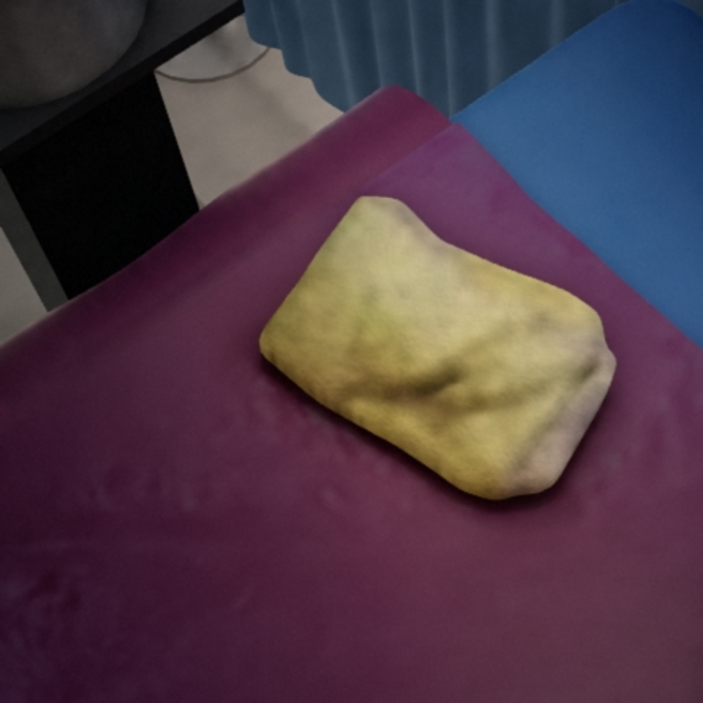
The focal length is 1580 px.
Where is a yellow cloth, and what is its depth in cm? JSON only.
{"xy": [451, 336], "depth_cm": 74.2}
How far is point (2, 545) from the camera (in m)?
0.741
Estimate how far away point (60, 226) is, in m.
1.018
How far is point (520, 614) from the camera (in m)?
0.718
